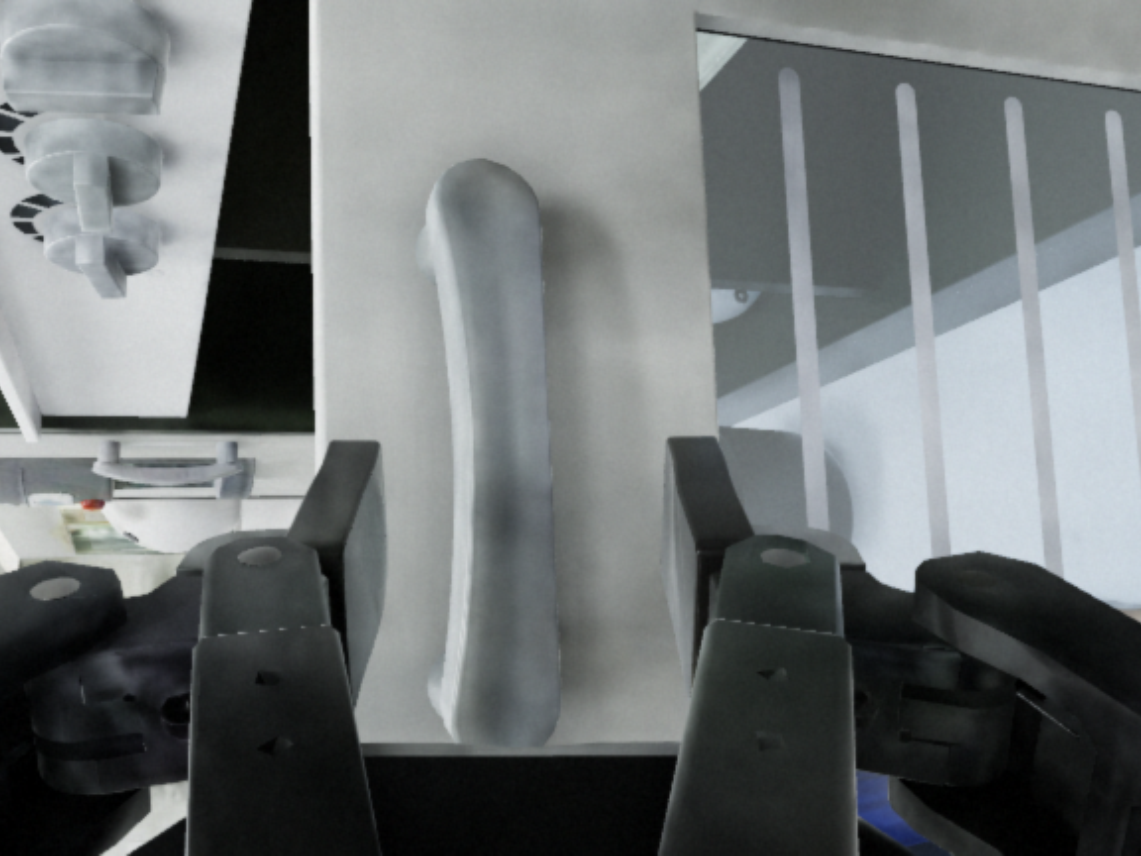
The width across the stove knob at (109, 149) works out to 4.1 cm.
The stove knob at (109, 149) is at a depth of 34.5 cm.
